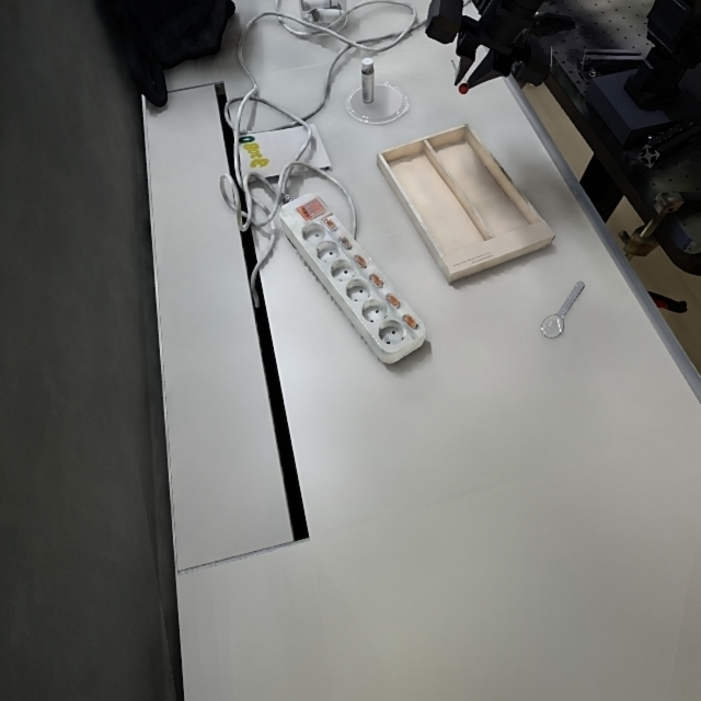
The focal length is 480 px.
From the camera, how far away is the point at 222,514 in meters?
0.602

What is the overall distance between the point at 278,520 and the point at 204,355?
0.265 metres

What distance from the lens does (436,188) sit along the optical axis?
0.830m

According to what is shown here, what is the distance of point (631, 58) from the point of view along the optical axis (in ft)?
2.850

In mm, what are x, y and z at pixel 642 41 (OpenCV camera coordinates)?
(575, -610, 937)

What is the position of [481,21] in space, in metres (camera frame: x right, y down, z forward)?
(0.175, -0.440, 0.635)

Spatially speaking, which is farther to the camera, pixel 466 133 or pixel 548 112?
pixel 548 112

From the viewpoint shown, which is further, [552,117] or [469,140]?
[552,117]

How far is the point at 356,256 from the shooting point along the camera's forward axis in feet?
2.357

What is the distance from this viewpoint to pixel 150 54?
964mm

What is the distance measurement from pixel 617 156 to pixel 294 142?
1.882ft

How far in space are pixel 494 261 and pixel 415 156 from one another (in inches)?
10.72

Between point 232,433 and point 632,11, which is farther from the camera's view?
point 632,11

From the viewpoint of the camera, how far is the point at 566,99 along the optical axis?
0.914 m

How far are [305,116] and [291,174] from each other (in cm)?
15.3

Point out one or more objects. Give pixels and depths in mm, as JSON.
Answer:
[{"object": "clear plastic lid", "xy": [387, 101], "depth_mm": 930}, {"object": "spoon", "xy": [549, 324], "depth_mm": 701}, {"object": "white power strip", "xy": [374, 317], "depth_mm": 695}, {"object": "wooden tray", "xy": [466, 184], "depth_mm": 832}, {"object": "light grey cable", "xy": [237, 129], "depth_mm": 870}]

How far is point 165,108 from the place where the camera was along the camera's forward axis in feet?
3.126

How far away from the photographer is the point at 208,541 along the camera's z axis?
58.8 cm
